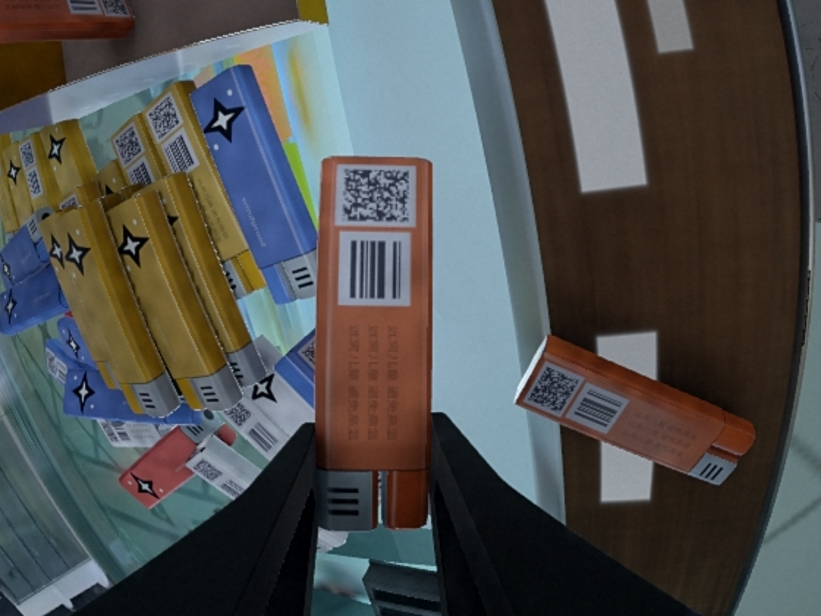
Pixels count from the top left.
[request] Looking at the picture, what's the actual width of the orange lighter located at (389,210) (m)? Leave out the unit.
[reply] 0.024
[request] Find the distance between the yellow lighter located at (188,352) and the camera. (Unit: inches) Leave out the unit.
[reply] 6.4
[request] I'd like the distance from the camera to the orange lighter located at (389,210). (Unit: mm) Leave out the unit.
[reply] 105
